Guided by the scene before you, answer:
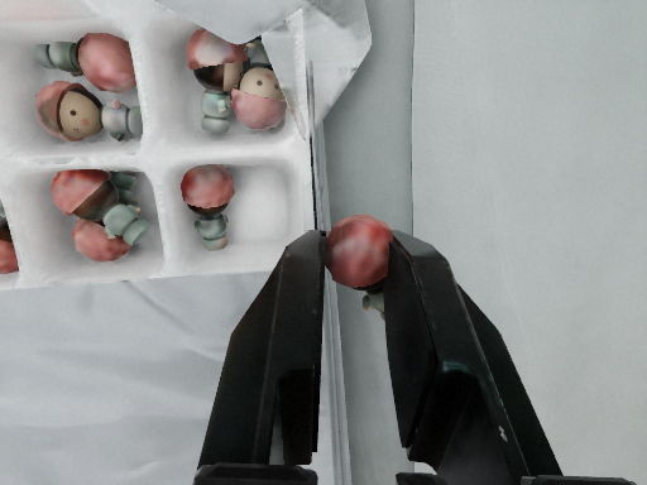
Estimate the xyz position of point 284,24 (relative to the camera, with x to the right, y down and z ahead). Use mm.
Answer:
(-11, -63, 116)

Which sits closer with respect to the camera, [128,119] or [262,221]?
[128,119]

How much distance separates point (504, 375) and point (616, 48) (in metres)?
0.150

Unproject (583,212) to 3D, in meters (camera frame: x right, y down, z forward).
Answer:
(0.107, -0.012, 0.165)

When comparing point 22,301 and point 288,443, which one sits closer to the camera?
point 288,443

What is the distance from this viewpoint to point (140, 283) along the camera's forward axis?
5.18 inches

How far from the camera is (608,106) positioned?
0.154 metres

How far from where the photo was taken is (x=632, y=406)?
193mm

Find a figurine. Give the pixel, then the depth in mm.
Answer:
[92, 53], 121 mm

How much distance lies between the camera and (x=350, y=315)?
6.78 inches

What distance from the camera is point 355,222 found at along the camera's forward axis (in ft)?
0.318

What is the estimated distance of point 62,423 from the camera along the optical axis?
143 mm

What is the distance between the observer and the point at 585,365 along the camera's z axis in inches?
7.30

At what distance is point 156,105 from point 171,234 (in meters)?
0.040

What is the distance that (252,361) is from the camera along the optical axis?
0.066 metres

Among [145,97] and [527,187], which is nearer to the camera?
[145,97]

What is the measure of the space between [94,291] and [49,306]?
0.61 inches

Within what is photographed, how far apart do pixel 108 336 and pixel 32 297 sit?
0.087ft
